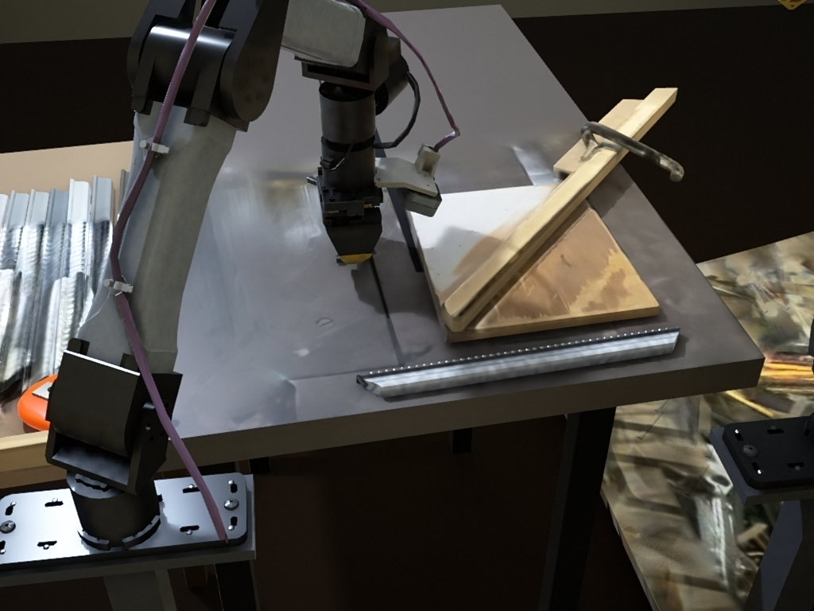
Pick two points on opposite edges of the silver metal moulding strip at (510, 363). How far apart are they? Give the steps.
Real span ≈ 31.9 cm
Endpoints: (364, 386), (677, 338)
Apparent span = √((677 - 364)² + (386 - 338)²) = 317 px
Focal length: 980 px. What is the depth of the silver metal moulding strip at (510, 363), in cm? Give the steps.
Depth = focal length × real span / apparent span = 980 × 31.9 / 317 = 98.6 cm
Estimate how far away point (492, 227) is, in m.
1.138
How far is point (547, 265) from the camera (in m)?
1.080
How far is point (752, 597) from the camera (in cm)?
101.8
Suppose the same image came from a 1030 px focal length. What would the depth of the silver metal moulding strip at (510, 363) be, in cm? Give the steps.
Depth = focal length × real span / apparent span = 1030 × 31.9 / 317 = 103.6 cm
